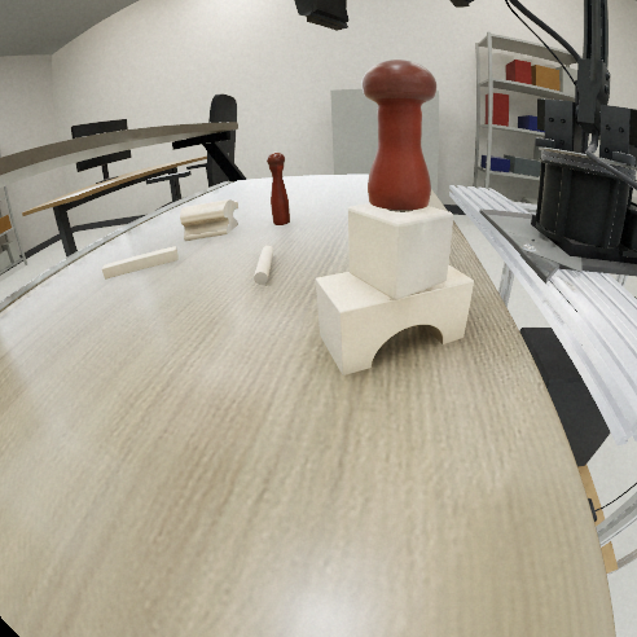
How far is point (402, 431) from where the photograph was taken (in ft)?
0.324

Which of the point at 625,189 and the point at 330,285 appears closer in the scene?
the point at 330,285

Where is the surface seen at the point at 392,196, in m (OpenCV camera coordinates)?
(0.026, -0.043, 0.105)

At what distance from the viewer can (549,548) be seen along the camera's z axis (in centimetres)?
5.4

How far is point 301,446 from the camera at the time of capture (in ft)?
0.321

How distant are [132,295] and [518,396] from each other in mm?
232

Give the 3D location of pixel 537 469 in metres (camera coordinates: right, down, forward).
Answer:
(0.067, 0.049, 0.076)

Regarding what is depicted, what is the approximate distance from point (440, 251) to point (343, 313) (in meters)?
0.043

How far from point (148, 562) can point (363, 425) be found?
81 millimetres

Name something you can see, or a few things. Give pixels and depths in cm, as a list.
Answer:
- cube (391, 244): 10.1 cm
- wooden block (363, 317): 11.2 cm
- dark red wooden pin (275, 158): 27.1 cm
- dark red wooden peg (400, 105): 9.0 cm
- wooden square stick (145, 258): 23.7 cm

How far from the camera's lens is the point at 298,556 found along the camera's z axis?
67 millimetres

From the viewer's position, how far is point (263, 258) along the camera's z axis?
212 mm

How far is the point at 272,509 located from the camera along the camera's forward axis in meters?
0.079

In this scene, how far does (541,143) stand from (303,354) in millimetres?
267

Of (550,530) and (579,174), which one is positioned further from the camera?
(579,174)

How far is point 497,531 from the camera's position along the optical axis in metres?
0.064

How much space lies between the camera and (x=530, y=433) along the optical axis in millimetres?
88

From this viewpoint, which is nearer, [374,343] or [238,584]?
[238,584]
